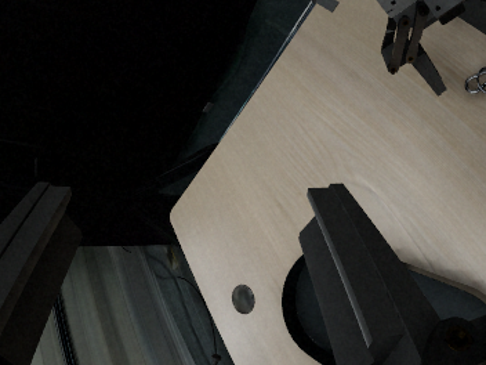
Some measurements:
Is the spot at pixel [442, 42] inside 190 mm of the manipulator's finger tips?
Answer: No
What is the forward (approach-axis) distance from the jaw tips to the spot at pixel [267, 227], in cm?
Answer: 29.8 cm
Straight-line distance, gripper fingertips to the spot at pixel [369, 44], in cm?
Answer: 39.7 cm
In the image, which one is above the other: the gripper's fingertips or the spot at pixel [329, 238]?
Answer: The gripper's fingertips
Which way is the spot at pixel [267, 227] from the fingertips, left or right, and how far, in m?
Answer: 0.097 m to the right
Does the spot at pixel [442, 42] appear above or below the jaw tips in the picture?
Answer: Above
